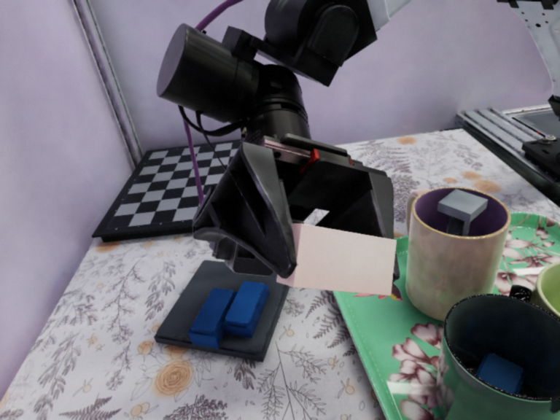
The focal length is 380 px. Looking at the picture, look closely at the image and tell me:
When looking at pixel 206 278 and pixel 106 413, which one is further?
pixel 206 278

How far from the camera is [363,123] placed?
865 mm

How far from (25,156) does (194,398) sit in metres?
0.379

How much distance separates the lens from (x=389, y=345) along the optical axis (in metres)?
0.382

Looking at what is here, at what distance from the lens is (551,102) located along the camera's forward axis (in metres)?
0.537

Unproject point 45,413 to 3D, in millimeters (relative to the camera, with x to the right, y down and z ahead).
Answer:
(-230, 200, 372)

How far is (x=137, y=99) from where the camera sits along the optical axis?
80.1cm

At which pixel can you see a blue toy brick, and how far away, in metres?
(245, 299), 0.420 metres

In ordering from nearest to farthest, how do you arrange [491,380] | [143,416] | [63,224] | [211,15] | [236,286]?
[491,380], [211,15], [143,416], [236,286], [63,224]

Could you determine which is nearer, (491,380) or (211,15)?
(491,380)

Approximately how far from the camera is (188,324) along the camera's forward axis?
425mm

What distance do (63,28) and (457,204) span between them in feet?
2.217

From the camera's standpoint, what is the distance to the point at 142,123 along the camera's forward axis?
830 millimetres

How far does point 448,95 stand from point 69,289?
822 mm

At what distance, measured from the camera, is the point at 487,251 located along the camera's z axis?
33.8cm

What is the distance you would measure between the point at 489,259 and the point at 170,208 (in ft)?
1.543

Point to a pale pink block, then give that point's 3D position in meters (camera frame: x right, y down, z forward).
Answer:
(364,270), at (0.046, 0.033, 0.207)

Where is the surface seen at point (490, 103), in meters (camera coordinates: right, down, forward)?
(0.476, -0.242, 0.860)

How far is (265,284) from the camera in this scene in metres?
0.442
